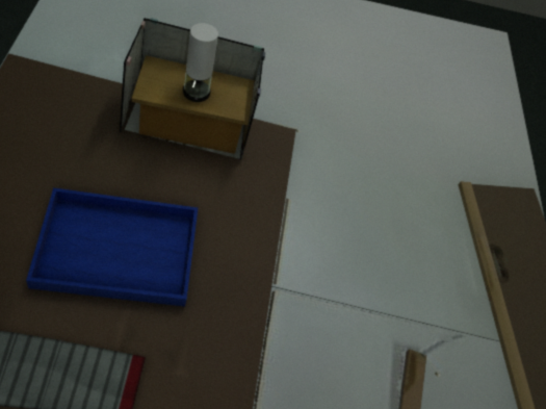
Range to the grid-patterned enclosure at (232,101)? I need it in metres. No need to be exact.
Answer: Roughly 1.4 meters.
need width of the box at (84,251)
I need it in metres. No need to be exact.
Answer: Roughly 0.2 meters.
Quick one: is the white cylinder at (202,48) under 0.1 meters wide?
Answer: Yep.
